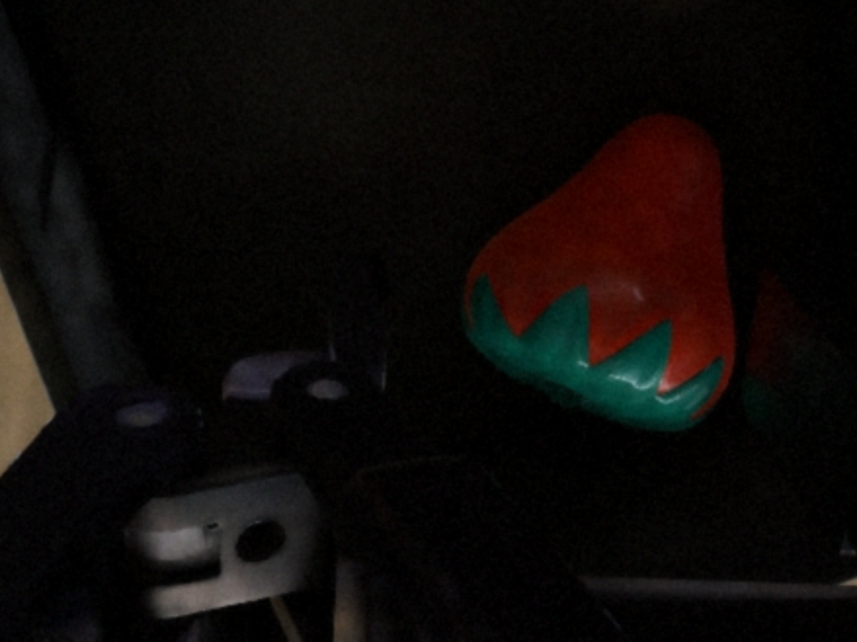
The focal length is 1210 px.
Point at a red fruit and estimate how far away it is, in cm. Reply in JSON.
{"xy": [635, 297], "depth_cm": 17.6}
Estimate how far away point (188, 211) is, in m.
0.203
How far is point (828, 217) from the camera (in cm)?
22.7
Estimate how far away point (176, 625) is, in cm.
12.3
